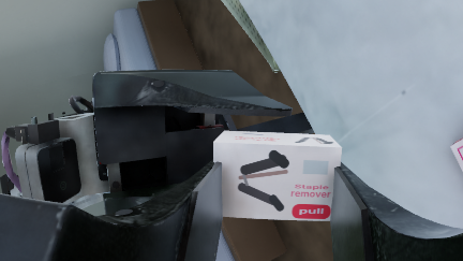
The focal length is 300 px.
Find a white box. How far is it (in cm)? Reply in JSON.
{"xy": [299, 190], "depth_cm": 13.4}
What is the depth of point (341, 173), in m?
0.119
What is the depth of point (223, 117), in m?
0.539
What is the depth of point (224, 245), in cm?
154.8
